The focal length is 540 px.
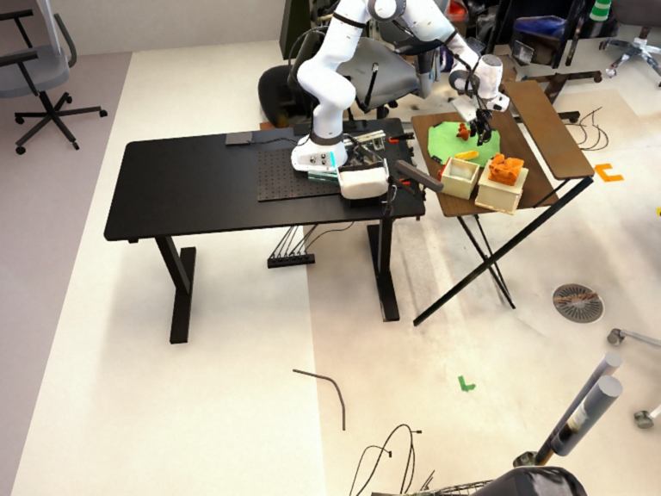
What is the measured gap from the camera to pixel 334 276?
9.145 feet

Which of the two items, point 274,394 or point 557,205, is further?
point 274,394

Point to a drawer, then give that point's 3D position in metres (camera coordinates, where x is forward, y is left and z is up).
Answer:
[457,173], at (2.162, -0.504, 0.296)

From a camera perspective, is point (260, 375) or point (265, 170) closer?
point (265, 170)

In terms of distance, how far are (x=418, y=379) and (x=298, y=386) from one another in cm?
53.1

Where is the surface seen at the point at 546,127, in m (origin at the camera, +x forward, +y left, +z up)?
(2.158, -0.858, 0.476)

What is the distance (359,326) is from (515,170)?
3.469 feet

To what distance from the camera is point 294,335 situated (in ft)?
8.442

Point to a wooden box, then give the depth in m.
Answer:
(504, 197), 1.991 m

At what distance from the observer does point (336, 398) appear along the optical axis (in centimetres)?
235.3

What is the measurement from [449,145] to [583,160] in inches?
20.92

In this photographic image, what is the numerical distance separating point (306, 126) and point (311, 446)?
136.7cm

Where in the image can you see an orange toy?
[507,173]

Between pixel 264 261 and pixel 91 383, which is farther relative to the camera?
pixel 264 261

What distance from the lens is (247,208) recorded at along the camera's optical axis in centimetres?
210.6

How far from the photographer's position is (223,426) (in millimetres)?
2300

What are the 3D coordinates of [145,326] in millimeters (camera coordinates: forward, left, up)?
(2656, 901, -384)

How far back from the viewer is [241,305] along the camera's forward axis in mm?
2706

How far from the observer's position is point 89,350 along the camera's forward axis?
2.589 metres

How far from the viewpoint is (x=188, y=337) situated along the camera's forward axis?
2.599 metres

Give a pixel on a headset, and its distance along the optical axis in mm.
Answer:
(377, 184), 1962 mm
